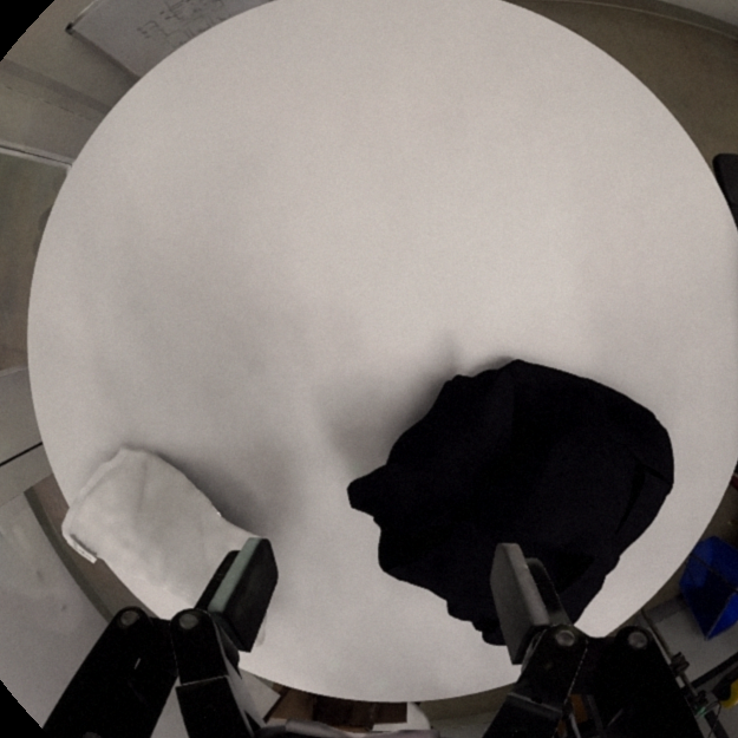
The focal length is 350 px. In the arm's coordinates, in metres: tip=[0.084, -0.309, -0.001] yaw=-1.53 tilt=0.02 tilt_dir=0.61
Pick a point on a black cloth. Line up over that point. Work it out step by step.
Black cloth: pixel (566, 436)
Spot straight below the gripper: (391, 480)
Gap right in the picture ≈ 0.095 m
Gap up in the picture ≈ 0.014 m
Picture right, in the arm's axes = (cos(yaw), sin(yaw)) = (cos(-1.53), sin(-1.53)) = (0.041, -0.999)
Picture up, in the arm's axes = (-sin(yaw), cos(yaw)) = (0.999, 0.041)
Move = gap right × picture right + gap up × picture up = 0.095 × (0.041, -0.999) + 0.014 × (0.999, 0.041) = (0.018, -0.094) m
New position = tip + move = (0.084, -0.309) + (0.018, -0.094) = (0.102, -0.403) m
Length of the move = √(0.018² + (-0.094)²) = 0.096 m
Lined up before moving (within 0.02 m)? 0.096 ≥ 0.02, so no
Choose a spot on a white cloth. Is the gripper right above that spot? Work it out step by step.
White cloth: pixel (161, 550)
Spot straight below the gripper: (391, 480)
Gap right in the picture ≈ -0.222 m
Gap up in the picture ≈ -0.127 m
Picture right, in the arm's axes = (cos(yaw), sin(yaw)) = (cos(-1.53), sin(-1.53)) = (0.041, -0.999)
Picture up, in the arm's axes = (-sin(yaw), cos(yaw)) = (0.999, 0.041)
Move = gap right × picture right + gap up × picture up = -0.222 × (0.041, -0.999) + (-0.127) × (0.999, 0.041) = (-0.136, 0.217) m
New position = tip + move = (0.084, -0.309) + (-0.136, 0.217) = (-0.052, -0.092) m
Length of the move = √((-0.136)² + 0.217²) = 0.256 m
Lined up (within 0.02 m)? 0.256 ≥ 0.02, so no
